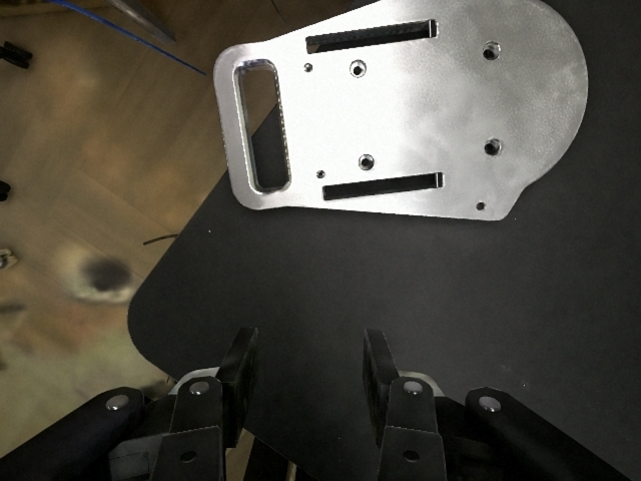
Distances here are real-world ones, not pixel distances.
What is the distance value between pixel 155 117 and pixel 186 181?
0.199 m

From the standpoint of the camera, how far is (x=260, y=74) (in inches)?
39.38

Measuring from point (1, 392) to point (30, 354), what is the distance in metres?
0.198

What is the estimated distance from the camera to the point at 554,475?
6.7 centimetres

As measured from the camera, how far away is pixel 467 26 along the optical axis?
26.3cm

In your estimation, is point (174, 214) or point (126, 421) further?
point (174, 214)

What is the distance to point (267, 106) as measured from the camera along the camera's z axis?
1018 millimetres

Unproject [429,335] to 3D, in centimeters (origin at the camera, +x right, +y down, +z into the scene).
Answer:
(10.4, 9.0, 33.9)

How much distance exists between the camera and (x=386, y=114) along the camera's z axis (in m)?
0.277

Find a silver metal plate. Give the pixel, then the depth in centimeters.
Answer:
(530, 115), 27.5 centimeters

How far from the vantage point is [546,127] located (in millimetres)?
277

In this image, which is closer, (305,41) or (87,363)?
(305,41)

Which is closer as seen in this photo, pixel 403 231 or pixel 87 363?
pixel 403 231

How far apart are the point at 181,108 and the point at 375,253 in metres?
0.922

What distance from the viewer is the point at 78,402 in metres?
1.245

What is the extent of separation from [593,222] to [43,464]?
1.267 ft

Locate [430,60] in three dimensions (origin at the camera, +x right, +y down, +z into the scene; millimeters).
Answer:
(83, -136, 268)

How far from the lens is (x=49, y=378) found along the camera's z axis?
1.227m
